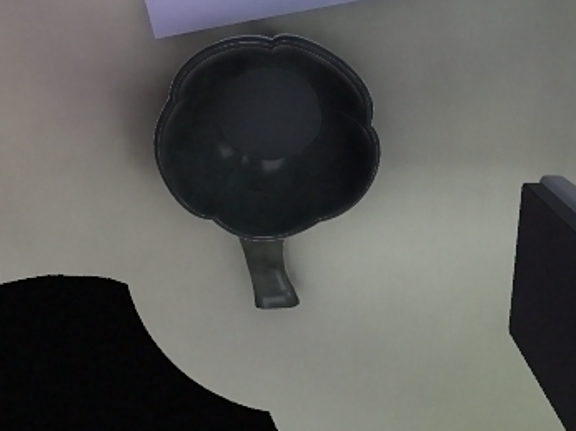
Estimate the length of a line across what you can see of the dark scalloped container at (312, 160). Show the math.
True size ≈ 6.4 cm
Edges: (166, 101), (346, 211)
Size in the image = sqrt((346 - 166)^2 + (211 - 101)^2) = 211 px
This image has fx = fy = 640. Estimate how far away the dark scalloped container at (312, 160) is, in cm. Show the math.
Depth = focal length * true size / size in the image = 640 * 6.4 / 211 = 19.4 cm
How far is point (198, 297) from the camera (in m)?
0.244
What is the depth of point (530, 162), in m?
0.217
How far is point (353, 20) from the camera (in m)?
0.194
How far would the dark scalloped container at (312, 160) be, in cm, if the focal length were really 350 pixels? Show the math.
Depth = focal length * true size / size in the image = 350 * 6.4 / 211 = 10.6 cm
